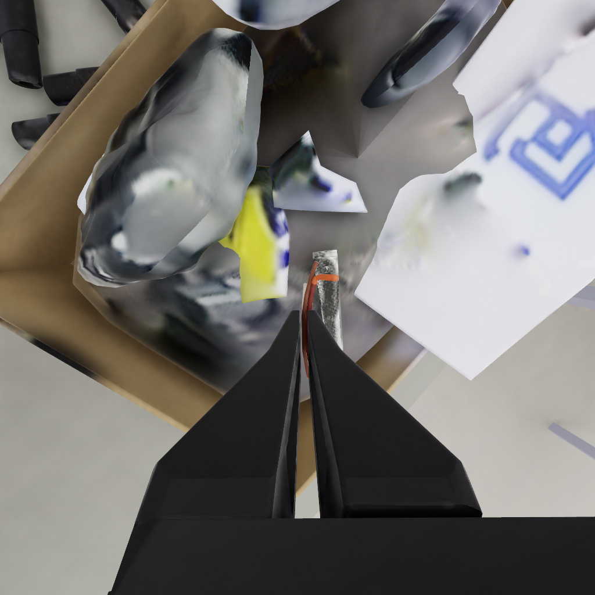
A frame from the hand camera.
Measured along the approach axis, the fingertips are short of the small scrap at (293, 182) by 2 in.
